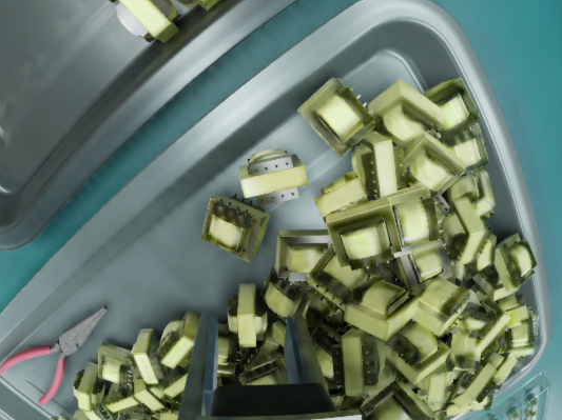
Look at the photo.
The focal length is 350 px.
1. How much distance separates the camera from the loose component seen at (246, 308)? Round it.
Looks like 0.15 m.
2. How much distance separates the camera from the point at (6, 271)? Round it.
Looks like 0.16 m.
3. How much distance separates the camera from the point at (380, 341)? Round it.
Looks like 0.13 m.
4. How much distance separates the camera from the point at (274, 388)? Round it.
Looks like 0.06 m.
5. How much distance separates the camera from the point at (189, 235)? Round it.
Looks like 0.16 m.
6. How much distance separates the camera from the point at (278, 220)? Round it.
Looks like 0.16 m.
